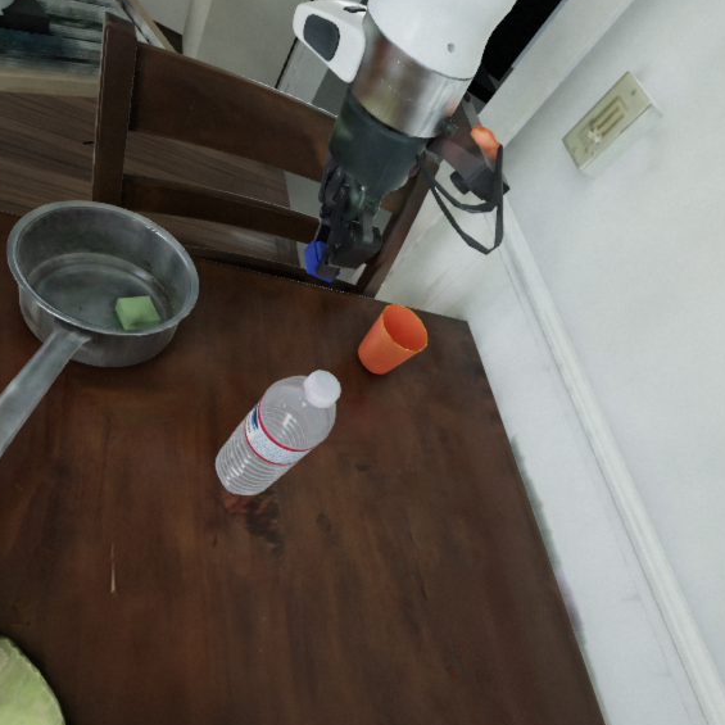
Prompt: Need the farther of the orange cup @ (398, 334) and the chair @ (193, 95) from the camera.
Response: The orange cup, by depth.

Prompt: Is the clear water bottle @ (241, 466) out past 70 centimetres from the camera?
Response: no

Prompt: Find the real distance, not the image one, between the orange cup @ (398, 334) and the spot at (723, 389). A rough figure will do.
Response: Approximately 42 centimetres.

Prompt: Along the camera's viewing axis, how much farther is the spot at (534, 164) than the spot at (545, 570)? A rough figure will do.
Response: 17 centimetres.

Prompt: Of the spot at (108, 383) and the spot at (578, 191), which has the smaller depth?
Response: The spot at (108, 383) sits closer.

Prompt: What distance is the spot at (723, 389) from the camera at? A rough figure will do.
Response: Somewhere near 53 centimetres.

